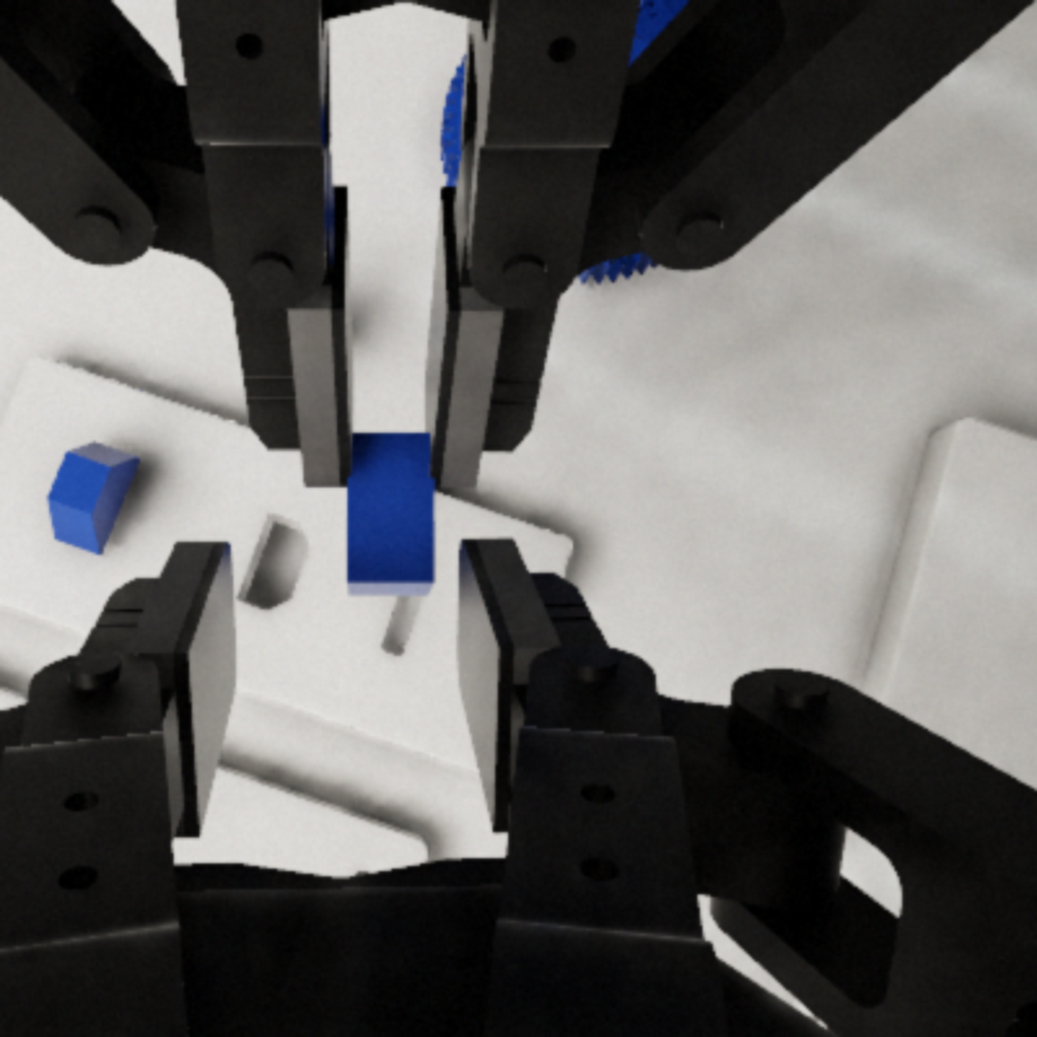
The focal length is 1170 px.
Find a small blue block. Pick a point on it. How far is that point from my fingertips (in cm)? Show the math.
Where the fingertips would meet: pixel (347, 626), depth ≈ 15.2 cm
Small blue block: pixel (89, 486), depth ≈ 21.6 cm
Ahead = object depth - fingertip depth = 21.6 - 15.2 = 6.4 cm
Right of the fingertips ≈ -5.0 cm
Down from the fingertips ≈ -2.0 cm
Total distance = sqrt(ahead^2 + right^2 + down^2) = sqrt(6.4^2 + (-5.0)^2 + (-2.0)^2) = 8.4 cm
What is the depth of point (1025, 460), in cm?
23.2
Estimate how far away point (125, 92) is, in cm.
12.7
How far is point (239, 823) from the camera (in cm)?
22.2
